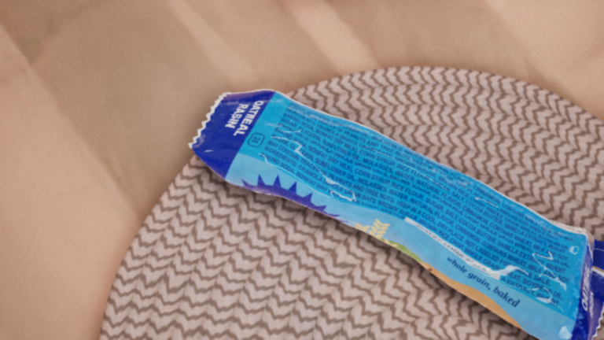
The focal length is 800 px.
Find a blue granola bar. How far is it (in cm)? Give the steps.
Location: (486, 224)
Endpoints: (390, 245), (430, 158)
Span in the image = sqrt((430 - 390)^2 + (245 - 158)^2) = 96 px
True span ≈ 2.8 cm
Distance = focal length * true span / span in the image = 800 * 2.8 / 96 = 23.3 cm
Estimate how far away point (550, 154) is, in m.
0.260
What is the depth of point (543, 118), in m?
0.264
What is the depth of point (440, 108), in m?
0.260
